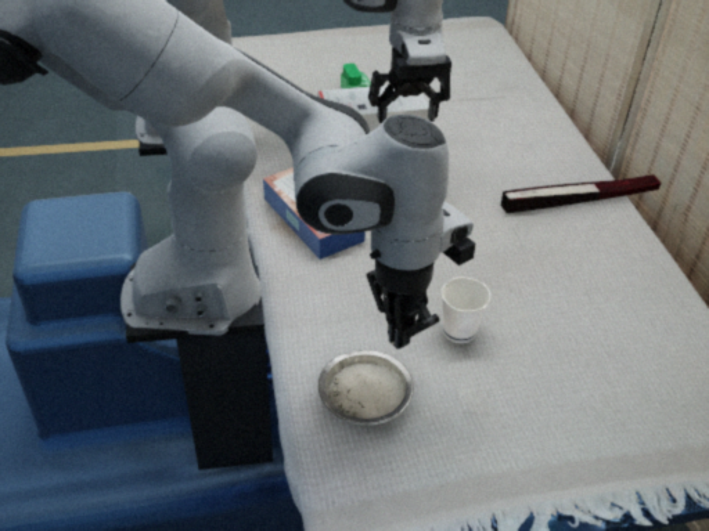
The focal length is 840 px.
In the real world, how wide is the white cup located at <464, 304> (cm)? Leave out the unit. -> 6
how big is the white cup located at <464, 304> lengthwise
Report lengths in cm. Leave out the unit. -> 10
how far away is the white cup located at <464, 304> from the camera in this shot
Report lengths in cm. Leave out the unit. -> 133
